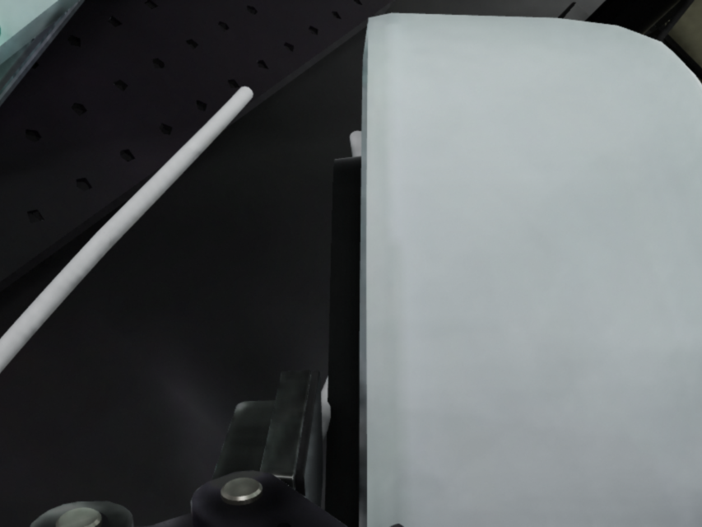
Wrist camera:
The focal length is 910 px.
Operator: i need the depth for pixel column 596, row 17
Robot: 58.2cm
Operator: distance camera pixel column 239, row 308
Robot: 36.2cm
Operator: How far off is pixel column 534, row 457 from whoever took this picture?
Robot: 14.0cm
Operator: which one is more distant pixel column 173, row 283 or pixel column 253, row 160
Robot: pixel column 253, row 160
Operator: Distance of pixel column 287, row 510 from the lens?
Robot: 10.8cm
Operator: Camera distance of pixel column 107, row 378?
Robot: 31.4cm
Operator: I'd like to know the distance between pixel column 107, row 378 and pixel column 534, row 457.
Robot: 20.7cm
